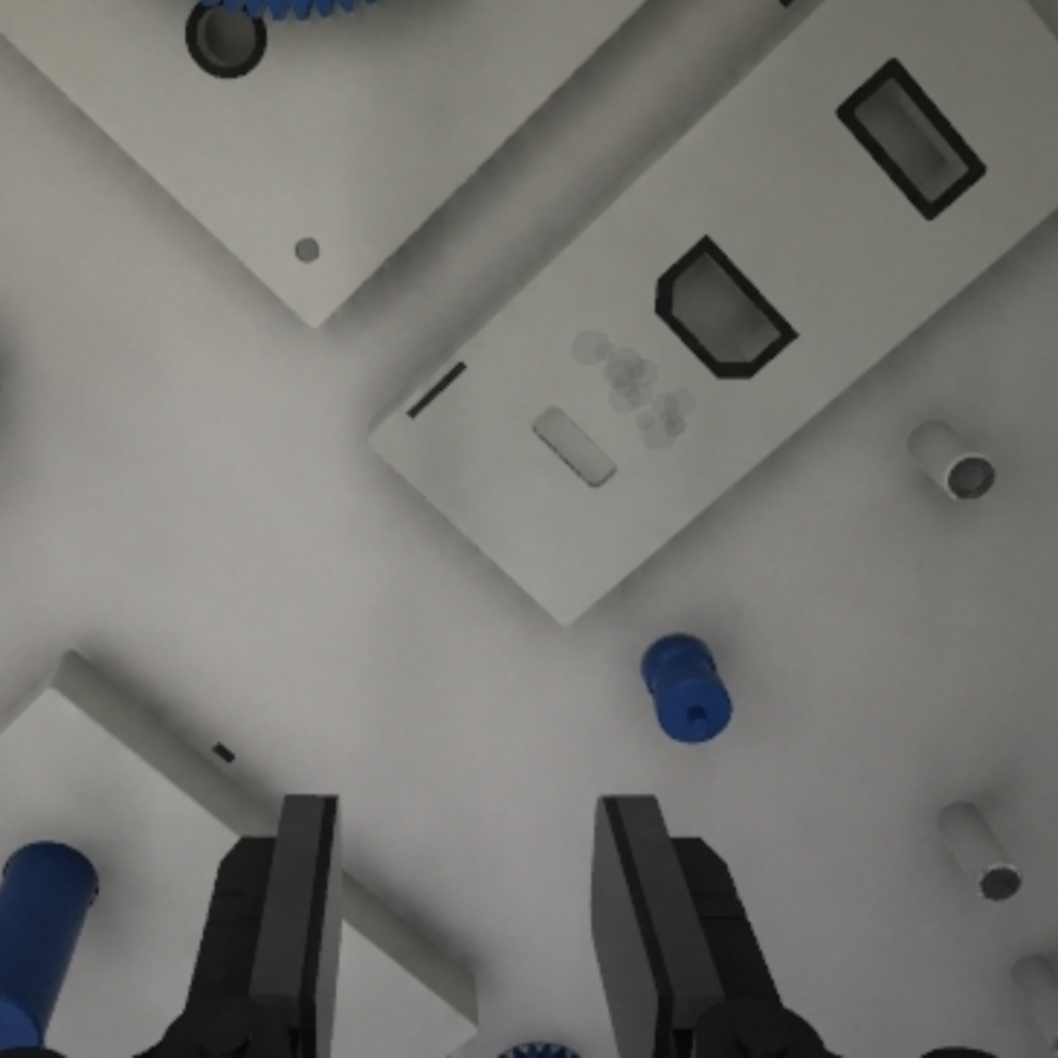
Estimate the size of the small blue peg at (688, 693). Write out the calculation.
Real size ≈ 1.9 cm
Endpoints: (669, 636), (704, 741)
Size in pixels = √((704 − 669)² + (741 − 636)²) = 111 px
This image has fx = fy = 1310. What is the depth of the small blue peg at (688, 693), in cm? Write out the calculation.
Depth = focal length × real size / size in pixels = 1310 × 1.9 / 111 = 22.4 cm
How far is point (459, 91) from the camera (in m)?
0.19
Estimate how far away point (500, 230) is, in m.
0.20
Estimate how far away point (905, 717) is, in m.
0.23
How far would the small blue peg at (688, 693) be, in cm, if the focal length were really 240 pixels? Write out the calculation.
Depth = focal length × real size / size in pixels = 240 × 1.9 / 111 = 4.1 cm
